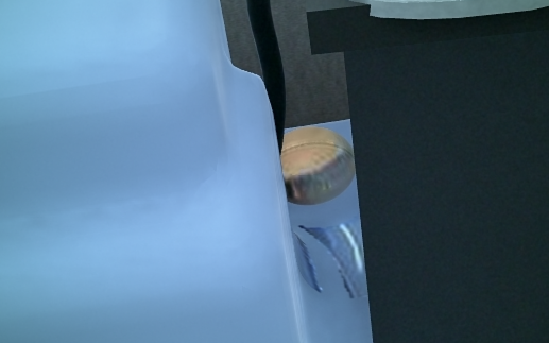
Let me know whether pixel [375, 79] is farther from the camera than 780 mm. no
What's the camera's distance to pixel [526, 212]? 646 mm
I'd like to know the distance between pixel [443, 81] and pixel [424, 125]. 33 mm
What is the true 3D distance from pixel [377, 123] to pixel [515, 170]? 95 mm
I want to know how far pixel [293, 84] is from pixel [526, 212]. 1061 mm
